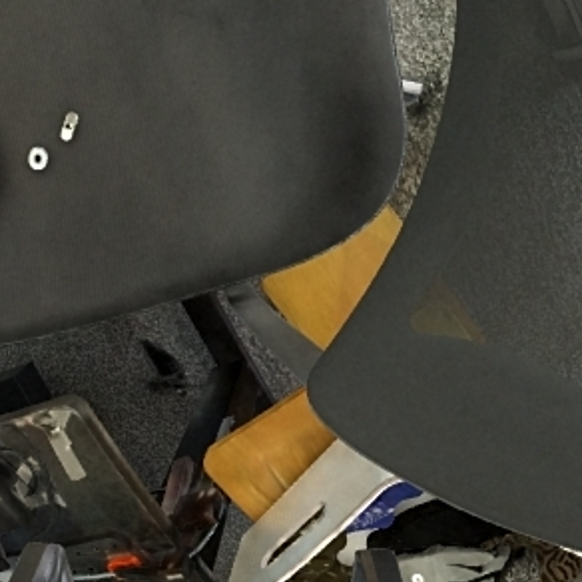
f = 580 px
Can you tell how far pixel (329,331) is from the camera? Answer in inches. A rough figure will do. Write numbers in words.
Answer: Fifty inches.
Pixel (297,114): less than 29 inches from camera? Return a boolean.
Answer: True
Let me know whether pixel (423,519) is farther from the camera than 9 inches. Return a boolean.
Answer: True
